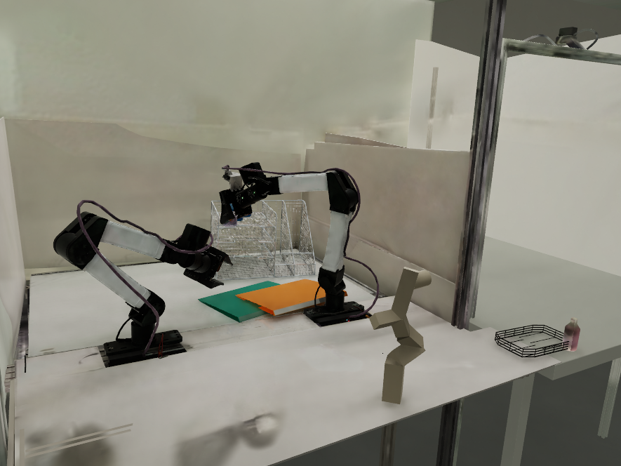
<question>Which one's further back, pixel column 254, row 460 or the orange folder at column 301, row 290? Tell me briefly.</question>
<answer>The orange folder at column 301, row 290 is further away.</answer>
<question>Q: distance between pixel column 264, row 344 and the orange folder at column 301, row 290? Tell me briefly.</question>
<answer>Just about 0.4 m.</answer>
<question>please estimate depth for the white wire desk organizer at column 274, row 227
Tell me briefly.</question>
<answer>Estimated at 2.0 m.</answer>
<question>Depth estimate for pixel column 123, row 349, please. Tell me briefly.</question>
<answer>1.3 m, roughly.</answer>
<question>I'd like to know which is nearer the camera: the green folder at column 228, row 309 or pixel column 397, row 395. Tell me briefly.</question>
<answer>Pixel column 397, row 395 is nearer the lens.</answer>
